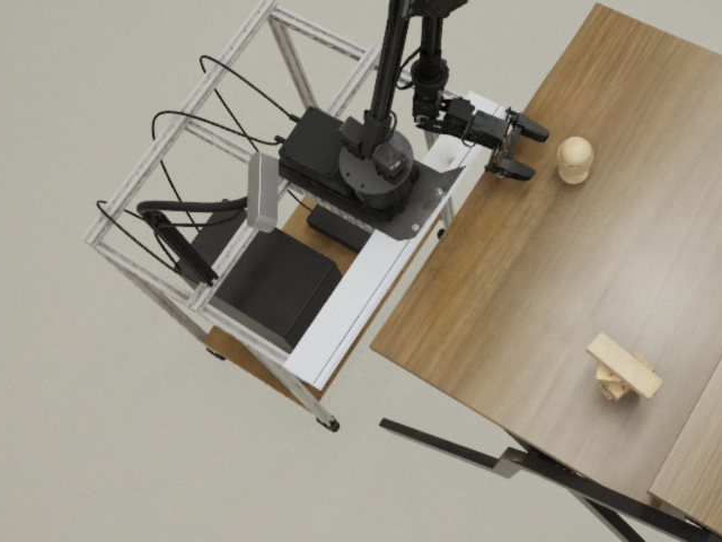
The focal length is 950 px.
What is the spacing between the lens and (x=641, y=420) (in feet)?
3.983

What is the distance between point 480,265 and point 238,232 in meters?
0.364

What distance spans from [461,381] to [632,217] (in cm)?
32.9

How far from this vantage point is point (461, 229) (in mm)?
1346

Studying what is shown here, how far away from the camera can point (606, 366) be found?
1.164 m

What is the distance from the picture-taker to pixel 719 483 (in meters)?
1.047

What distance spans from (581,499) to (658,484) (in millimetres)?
362

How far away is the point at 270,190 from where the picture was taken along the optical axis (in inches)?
40.21

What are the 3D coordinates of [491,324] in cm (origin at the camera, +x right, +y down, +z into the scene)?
(17.7, 7.3, 129.0)

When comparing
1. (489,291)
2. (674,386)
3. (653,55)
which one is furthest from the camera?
(653,55)

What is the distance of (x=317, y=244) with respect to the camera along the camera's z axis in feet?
6.492

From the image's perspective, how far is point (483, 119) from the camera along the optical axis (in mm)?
1291

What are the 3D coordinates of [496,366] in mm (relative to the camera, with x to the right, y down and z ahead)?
(182, 127, 1269)

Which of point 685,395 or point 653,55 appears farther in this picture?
point 653,55

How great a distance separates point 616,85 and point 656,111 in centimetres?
7.0

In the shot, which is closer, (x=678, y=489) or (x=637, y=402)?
(x=678, y=489)

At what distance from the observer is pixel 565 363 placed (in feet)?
4.119
